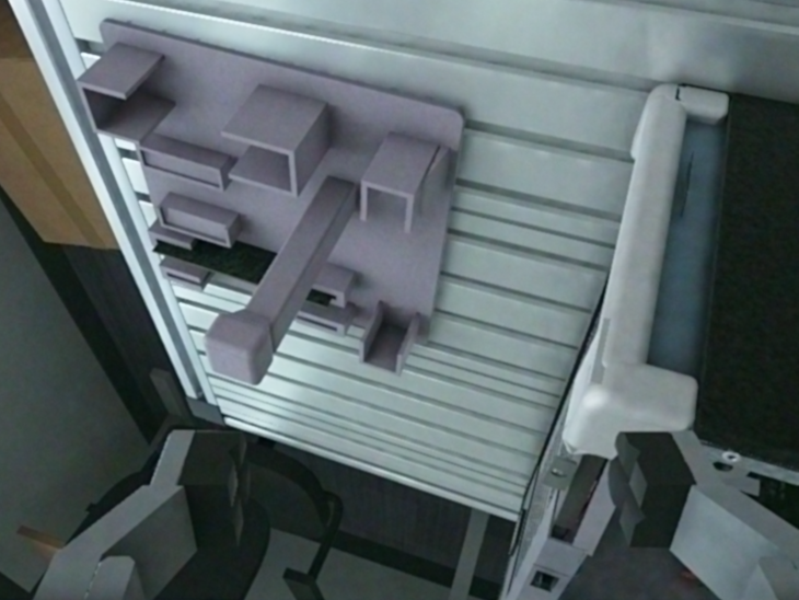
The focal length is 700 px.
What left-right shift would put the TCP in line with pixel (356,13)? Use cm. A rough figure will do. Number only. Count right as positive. -2
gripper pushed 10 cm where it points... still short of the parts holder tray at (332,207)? Yes
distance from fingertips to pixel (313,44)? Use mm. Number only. 268
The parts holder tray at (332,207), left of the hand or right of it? left
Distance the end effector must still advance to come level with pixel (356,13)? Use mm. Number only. 248
